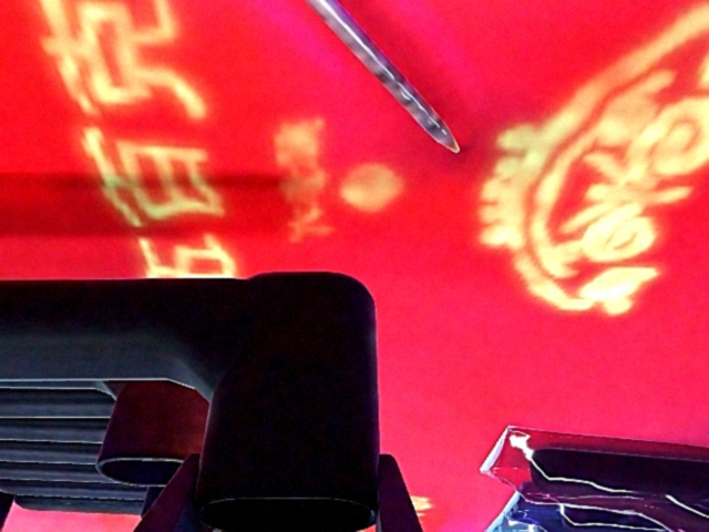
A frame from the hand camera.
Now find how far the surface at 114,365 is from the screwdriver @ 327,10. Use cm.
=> 8.3
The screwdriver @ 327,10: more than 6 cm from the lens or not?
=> Yes.
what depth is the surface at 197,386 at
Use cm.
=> 11.8
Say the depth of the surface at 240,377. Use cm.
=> 10.5
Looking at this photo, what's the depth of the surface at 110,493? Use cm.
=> 27.6
